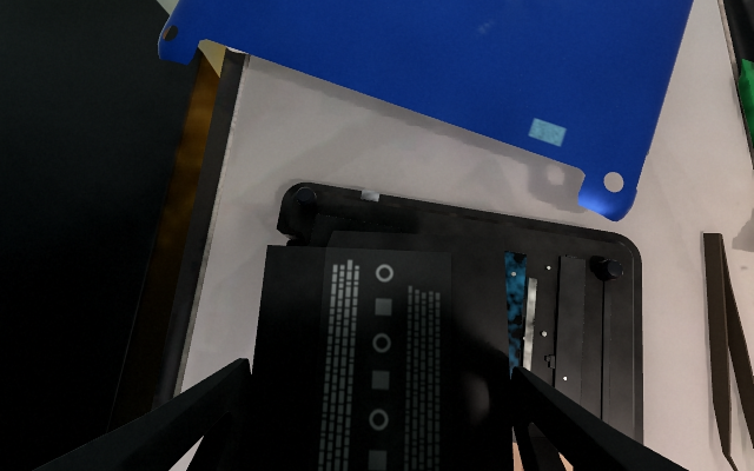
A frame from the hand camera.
Question: Suppose you drive the end effector forward by 3cm. Would you still come up short of the dark tweezers at (716, 289)? Reply YES or NO.
Answer: YES

Question: Sideways move to line up with the dark tweezers at (716, 289), please.
Answer: Right: 16.9cm

